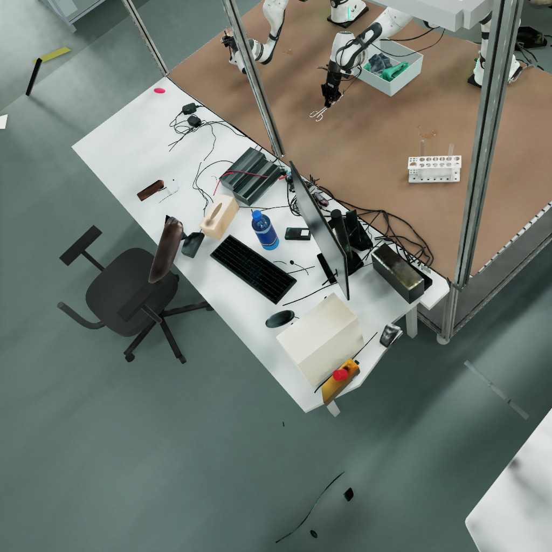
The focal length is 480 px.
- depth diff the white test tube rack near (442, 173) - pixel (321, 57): -2 feet
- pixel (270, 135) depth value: 8 feet
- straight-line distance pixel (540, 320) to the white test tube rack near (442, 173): 3 feet
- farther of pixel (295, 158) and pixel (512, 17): pixel (295, 158)
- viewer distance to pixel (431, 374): 8 feet
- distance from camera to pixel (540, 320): 8 feet
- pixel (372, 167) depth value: 8 feet
